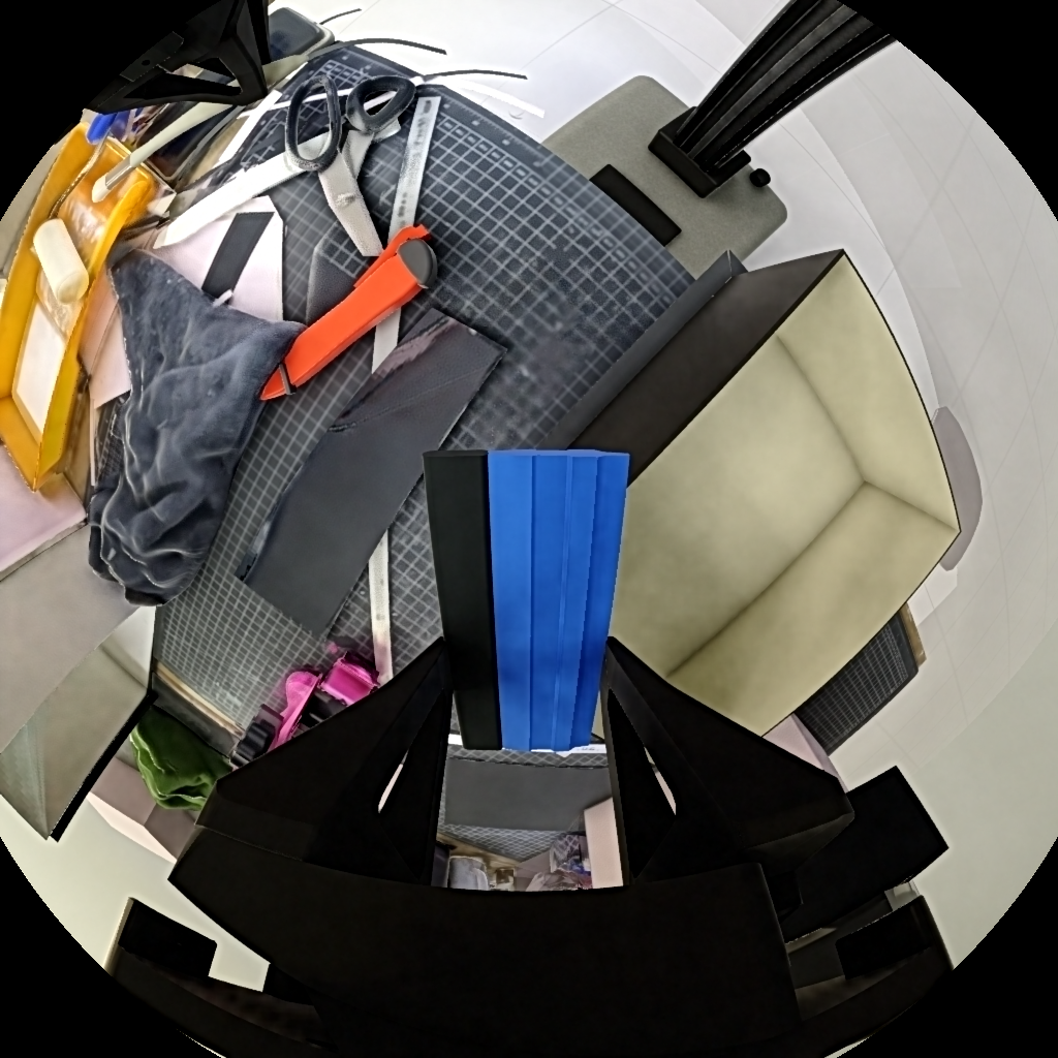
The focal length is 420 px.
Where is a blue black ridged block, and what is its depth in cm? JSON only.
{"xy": [537, 667], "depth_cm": 10.8}
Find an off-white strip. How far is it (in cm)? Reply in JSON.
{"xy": [245, 183], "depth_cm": 16.5}
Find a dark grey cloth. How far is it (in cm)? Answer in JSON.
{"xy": [144, 501], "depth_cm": 20.9}
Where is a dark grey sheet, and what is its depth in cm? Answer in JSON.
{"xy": [319, 578], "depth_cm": 28.1}
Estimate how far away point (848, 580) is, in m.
0.23
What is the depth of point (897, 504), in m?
0.22
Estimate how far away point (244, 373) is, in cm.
19.2
